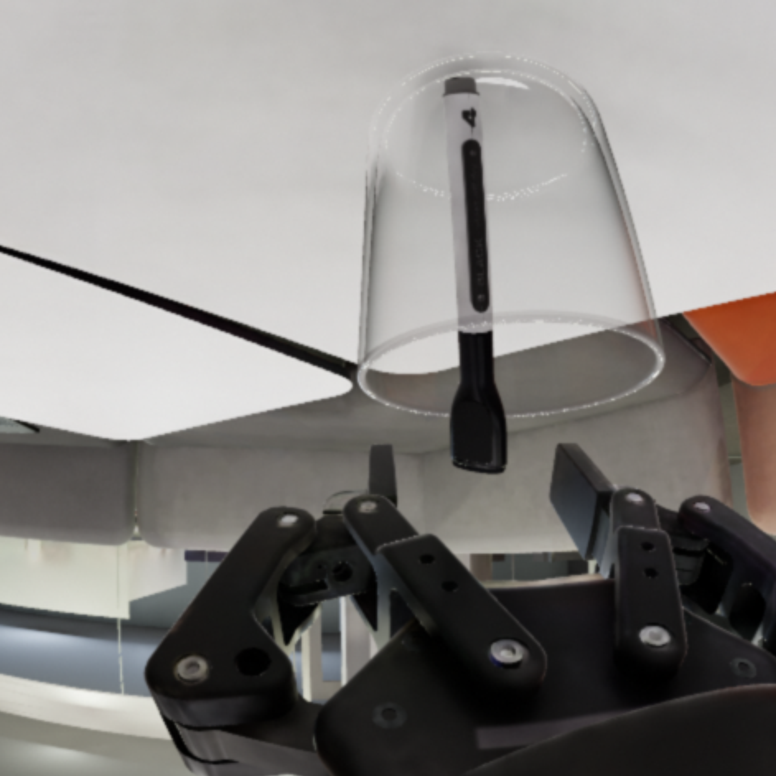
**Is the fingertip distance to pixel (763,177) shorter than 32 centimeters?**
Yes.

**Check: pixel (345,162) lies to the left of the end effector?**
Yes.

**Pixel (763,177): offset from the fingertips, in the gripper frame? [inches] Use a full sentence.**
In the end effector's own frame, reaching pixel (763,177) takes a move of 4.7 inches right, 4.4 inches up and 0.8 inches forward.

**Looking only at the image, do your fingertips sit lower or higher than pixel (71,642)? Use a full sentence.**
In the image, the fingertips appear higher than pixel (71,642).

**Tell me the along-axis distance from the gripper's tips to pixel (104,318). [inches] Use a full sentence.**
To be level with pixel (104,318), the gripper must still advance 5.5 inches.

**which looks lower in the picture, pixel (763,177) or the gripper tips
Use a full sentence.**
In the picture, the gripper tips appear lower than pixel (763,177).

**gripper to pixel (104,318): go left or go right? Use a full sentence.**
In this image, pixel (104,318) sits on the gripper's left.

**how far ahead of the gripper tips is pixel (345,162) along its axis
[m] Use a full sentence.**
The gripper's remaining advance to be level with pixel (345,162) is 0.039 meters.

